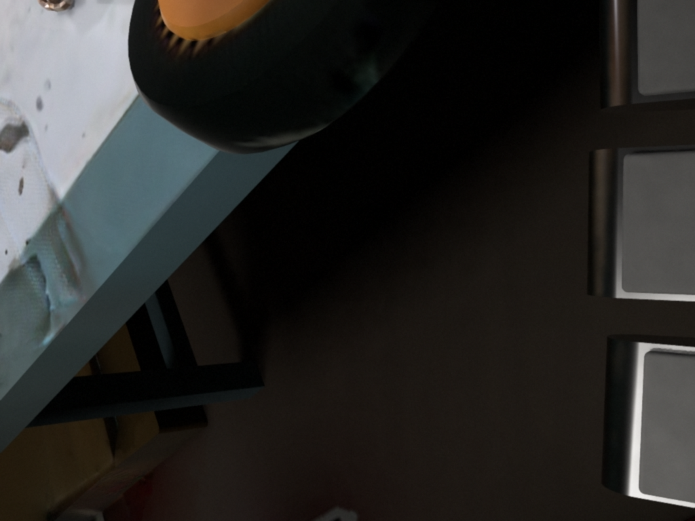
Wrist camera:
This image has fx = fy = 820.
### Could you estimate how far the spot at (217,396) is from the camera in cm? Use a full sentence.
From the lens, the spot at (217,396) is about 75.6 centimeters away.

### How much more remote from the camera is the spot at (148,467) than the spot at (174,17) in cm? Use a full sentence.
Along the optical axis, the spot at (148,467) is offset behind the spot at (174,17) by 74.7 centimeters.

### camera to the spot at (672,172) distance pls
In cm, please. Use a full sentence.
Seen from the camera, the spot at (672,172) lies at a depth of 14.9 centimeters.

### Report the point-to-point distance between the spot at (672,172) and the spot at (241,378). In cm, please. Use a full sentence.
A straight line from the spot at (672,172) to the spot at (241,378) would be 65.6 centimeters long.

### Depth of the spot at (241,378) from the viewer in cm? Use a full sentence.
The distance between the lens and the spot at (241,378) is 77.3 centimeters.

